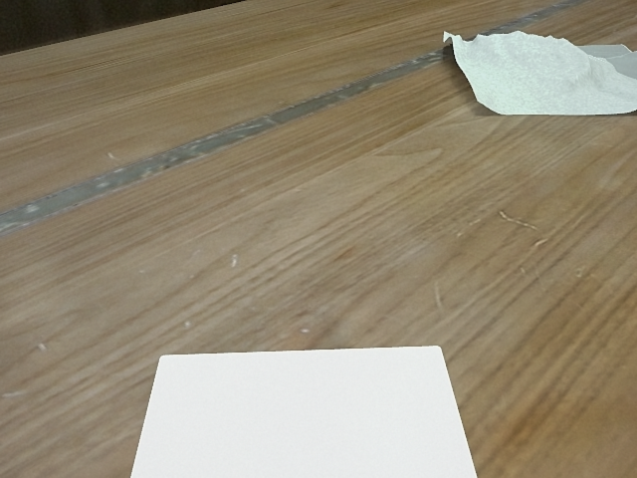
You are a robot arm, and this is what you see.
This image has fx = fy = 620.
Q: Does pixel (447, 21) appear deeper in the image than pixel (33, 112)? Write 1 for yes and 0 for no.
A: 1
Q: Determine whether the white tissue at (609, 85) is positioned farther from the camera than pixel (447, 149). Write 1 for yes and 0 for no.
A: 1
Q: Work out how far pixel (51, 125) is from the white tissue at (609, 85). Round it.
A: 14 inches.
Q: Is pixel (61, 475) less than 3.5 inches out from the lens? Write 1 for yes and 0 for no.
A: 0
Q: Tell me the distance from the viewpoint to pixel (275, 453). Round it.
A: 4 inches.
